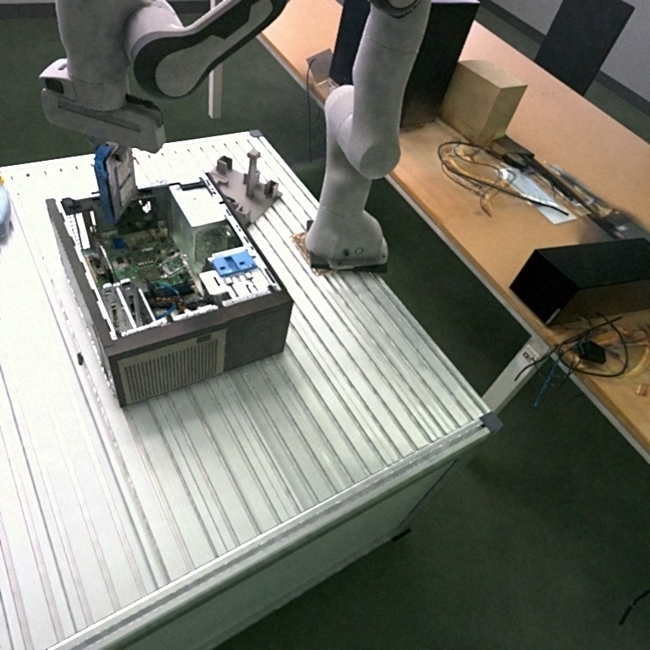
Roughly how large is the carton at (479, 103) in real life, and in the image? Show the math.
True size ≈ 26.7 cm
Edges: (448, 88), (511, 118)
Size in pixels = √((511 − 448)² + (118 − 88)²) = 70 px
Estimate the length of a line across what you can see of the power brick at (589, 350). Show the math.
True size ≈ 7.5 cm
Edges: (577, 347), (605, 355)
Size in pixels = √((605 − 577)² + (355 − 347)²) = 29 px
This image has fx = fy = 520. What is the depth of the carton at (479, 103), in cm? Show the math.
Distance = focal length × true size / size in pixels = 520 × 26.7 / 70 = 198.3 cm
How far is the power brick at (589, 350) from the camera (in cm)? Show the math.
Distance = focal length × true size / size in pixels = 520 × 7.5 / 29 = 134.5 cm
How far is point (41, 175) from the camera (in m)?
1.376
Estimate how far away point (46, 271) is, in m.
1.178
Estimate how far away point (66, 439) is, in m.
0.944
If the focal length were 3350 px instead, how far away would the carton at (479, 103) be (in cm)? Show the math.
Distance = focal length × true size / size in pixels = 3350 × 26.7 / 70 = 1277.8 cm
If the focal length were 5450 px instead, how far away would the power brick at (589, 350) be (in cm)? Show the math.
Distance = focal length × true size / size in pixels = 5450 × 7.5 / 29 = 1409.5 cm
